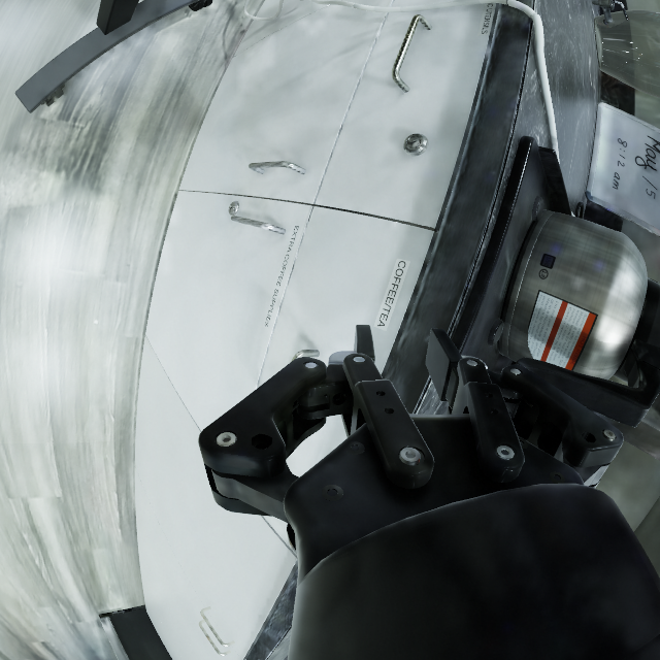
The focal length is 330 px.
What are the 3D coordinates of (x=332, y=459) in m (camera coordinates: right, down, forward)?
(0.001, 0.033, 0.080)

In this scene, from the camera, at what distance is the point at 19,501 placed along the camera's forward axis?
66.3 centimetres

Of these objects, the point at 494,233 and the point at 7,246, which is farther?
the point at 7,246

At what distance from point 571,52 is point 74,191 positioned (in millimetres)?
1025

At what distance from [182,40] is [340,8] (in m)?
0.52

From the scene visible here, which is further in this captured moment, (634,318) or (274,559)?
(274,559)

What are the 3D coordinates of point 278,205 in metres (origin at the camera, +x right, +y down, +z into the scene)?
(-0.066, -0.161, 0.403)

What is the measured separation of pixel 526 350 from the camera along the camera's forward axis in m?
0.26

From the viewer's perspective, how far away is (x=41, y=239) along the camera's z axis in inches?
22.28

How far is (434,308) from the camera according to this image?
240mm

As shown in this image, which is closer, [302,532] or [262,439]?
[302,532]

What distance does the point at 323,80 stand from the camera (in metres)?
0.36

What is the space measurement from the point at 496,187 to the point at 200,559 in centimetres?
78.9

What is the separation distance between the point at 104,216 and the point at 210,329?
50.0cm

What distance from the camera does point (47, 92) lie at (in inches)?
14.84

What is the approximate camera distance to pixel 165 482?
67.2cm

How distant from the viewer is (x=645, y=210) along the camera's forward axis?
0.44 m
